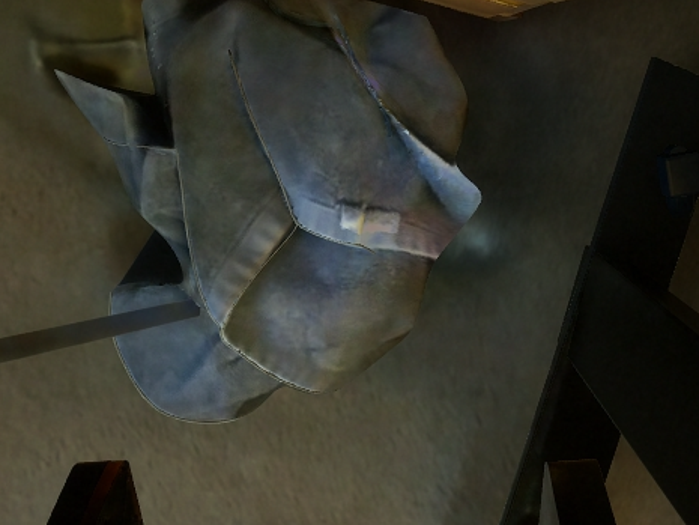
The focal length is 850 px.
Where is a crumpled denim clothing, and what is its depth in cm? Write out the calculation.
Position in the image: (299, 86)
Edge pixels: (138, 211), (461, 140)
Size in pixels = sqrt((461 - 138)^2 + (211 - 140)^2) = 331 px
Physical size: about 26.4 cm
Depth = focal length * physical size / size in pixels = 850 * 26.4 / 331 = 67.8 cm
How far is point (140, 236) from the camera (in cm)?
82.6
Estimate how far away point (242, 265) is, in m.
0.620
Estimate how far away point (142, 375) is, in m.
0.709
